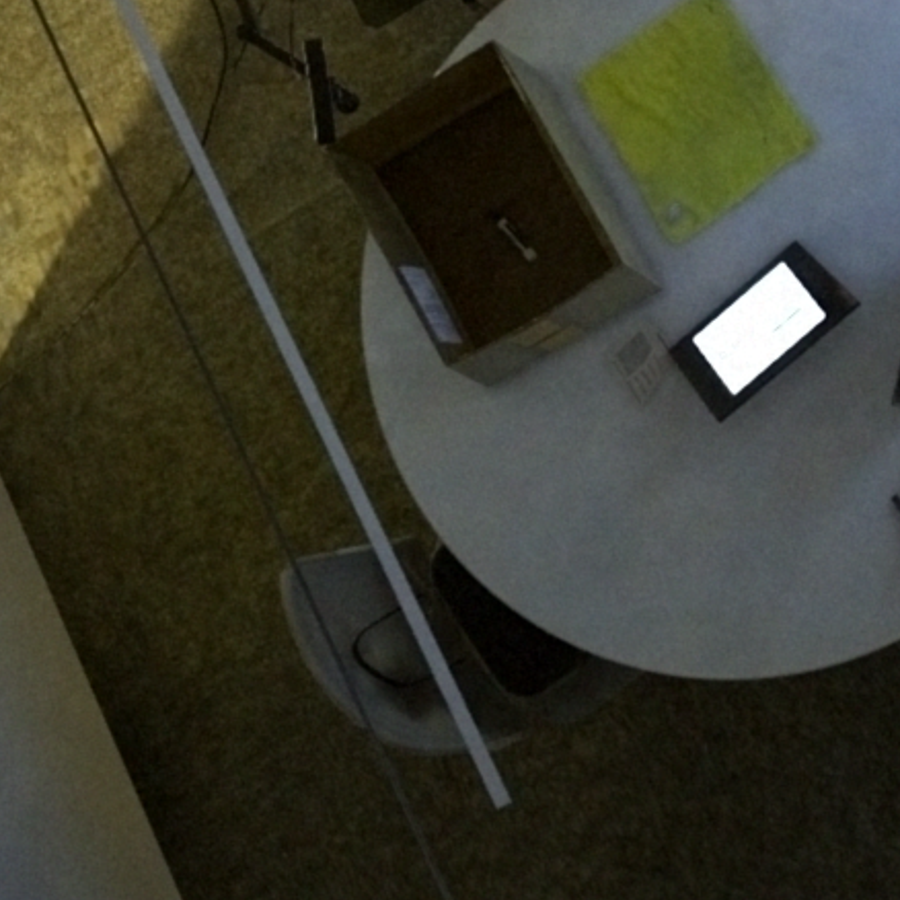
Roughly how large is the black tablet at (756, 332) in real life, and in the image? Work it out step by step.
True span ~ 31.0 cm
Endpoints: (692, 387), (829, 271)
Span in the image = sqrt((829 - 692)**2 + (387 - 271)**2) = 180 px
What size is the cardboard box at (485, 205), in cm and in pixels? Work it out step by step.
True span ~ 51.4 cm
Endpoints: (418, 88), (564, 344)
Span in the image = sqrt((564 - 418)**2 + (344 - 88)**2) = 295 px
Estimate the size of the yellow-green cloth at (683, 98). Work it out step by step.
True span ~ 36.1 cm
Endpoints: (641, 33), (746, 194)
Span in the image = sqrt((746 - 641)**2 + (194 - 33)**2) = 192 px
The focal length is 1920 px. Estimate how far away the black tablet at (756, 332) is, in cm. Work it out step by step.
Distance = focal length * true span / span in the image = 1920 * 31.0 / 180 = 330.7 cm
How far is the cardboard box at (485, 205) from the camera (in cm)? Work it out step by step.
Distance = focal length * true span / span in the image = 1920 * 51.4 / 295 = 334.5 cm
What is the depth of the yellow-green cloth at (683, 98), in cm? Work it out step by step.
Distance = focal length * true span / span in the image = 1920 * 36.1 / 192 = 361.0 cm
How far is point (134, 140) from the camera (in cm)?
445.9
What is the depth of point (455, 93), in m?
3.386
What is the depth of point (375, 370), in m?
3.509
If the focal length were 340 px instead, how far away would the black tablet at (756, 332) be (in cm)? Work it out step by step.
Distance = focal length * true span / span in the image = 340 * 31.0 / 180 = 58.6 cm
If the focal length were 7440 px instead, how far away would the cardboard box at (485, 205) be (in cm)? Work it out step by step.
Distance = focal length * true span / span in the image = 7440 * 51.4 / 295 = 1296.3 cm
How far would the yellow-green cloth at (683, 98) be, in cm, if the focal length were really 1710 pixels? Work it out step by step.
Distance = focal length * true span / span in the image = 1710 * 36.1 / 192 = 321.5 cm
